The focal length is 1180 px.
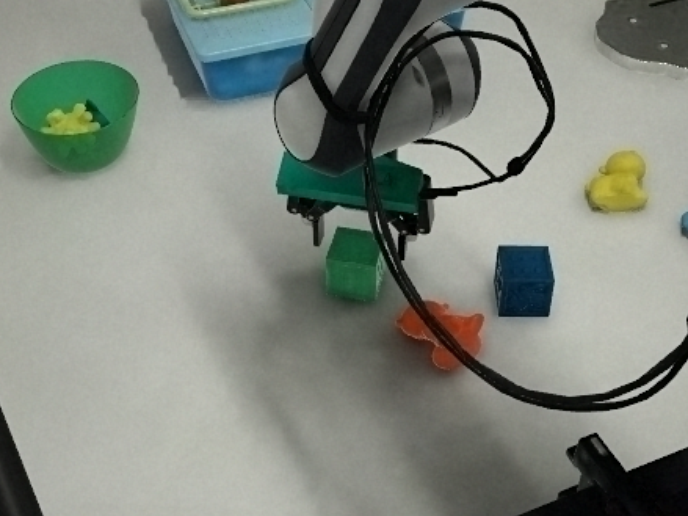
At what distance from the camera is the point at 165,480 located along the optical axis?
111.2cm

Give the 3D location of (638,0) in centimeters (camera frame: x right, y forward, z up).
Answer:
(41.9, 168.3, 36.6)

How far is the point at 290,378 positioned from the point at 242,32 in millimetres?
501

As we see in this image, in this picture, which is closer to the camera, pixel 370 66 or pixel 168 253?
pixel 370 66

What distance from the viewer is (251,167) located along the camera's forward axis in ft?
4.75

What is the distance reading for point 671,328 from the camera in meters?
1.25

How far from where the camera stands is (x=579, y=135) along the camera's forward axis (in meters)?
1.49

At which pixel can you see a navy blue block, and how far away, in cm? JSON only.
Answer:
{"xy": [527, 278], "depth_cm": 122.8}

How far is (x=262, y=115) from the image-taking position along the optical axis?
1.52m

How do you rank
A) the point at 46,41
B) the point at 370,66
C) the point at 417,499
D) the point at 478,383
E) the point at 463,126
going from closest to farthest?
the point at 370,66 → the point at 417,499 → the point at 478,383 → the point at 463,126 → the point at 46,41

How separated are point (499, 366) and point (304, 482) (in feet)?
0.79

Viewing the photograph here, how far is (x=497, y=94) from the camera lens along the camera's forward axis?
1.55 meters

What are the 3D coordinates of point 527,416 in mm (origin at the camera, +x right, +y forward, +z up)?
(180, 1167, -155)

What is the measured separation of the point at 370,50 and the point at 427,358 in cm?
44.3

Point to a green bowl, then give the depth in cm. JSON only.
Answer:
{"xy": [30, 107], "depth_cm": 144.8}

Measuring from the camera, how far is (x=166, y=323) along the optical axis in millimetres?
1257

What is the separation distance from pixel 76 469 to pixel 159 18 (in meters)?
0.79

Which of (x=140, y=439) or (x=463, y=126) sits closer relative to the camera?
(x=140, y=439)

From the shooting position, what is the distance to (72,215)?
138.3 cm

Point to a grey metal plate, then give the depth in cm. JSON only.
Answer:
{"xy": [665, 32], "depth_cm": 162.4}
